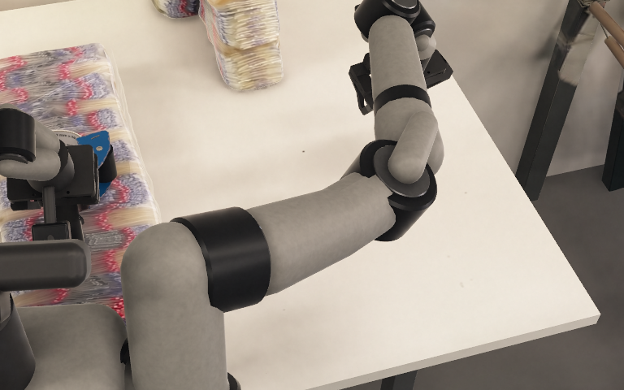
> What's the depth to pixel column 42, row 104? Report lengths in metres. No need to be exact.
1.4
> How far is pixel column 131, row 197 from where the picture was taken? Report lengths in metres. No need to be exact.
1.3
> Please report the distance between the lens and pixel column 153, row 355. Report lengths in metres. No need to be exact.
0.7
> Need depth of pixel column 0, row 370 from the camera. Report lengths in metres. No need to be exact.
0.7
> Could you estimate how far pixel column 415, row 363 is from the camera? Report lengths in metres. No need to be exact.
1.3
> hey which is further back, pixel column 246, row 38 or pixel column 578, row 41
pixel column 578, row 41
